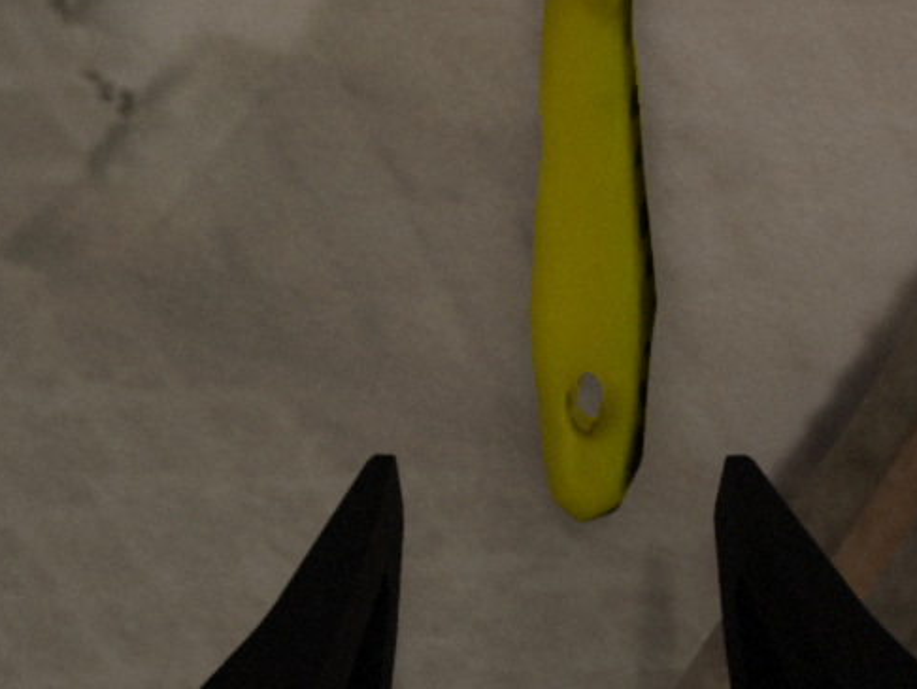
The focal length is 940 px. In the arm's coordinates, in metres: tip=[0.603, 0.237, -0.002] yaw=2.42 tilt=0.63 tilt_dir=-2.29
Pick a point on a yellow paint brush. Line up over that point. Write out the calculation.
Yellow paint brush: at (572, 280)
Spot straight below the gripper: (554, 423)
Gap right in the picture ≈ 0.003 m
Gap up in the picture ≈ 0.025 m
Picture right, in the arm's axes = (cos(yaw), sin(yaw)) = (cos(2.42), sin(2.42)) = (-0.751, 0.661)
Picture up, in the arm's axes = (-sin(yaw), cos(yaw)) = (-0.661, -0.751)
Move = gap right · picture right + gap up · picture up = 0.003 · (-0.751, 0.661) + 0.025 · (-0.661, -0.751) = (-0.019, -0.017) m
New position = tip + move = (0.603, 0.237) + (-0.019, -0.017) = (0.584, 0.220) m
Length of the move = √((-0.019)² + (-0.017)²) = 0.025 m
Lined up before moving (within 0.02 m)? 0.025 ≥ 0.02, so no
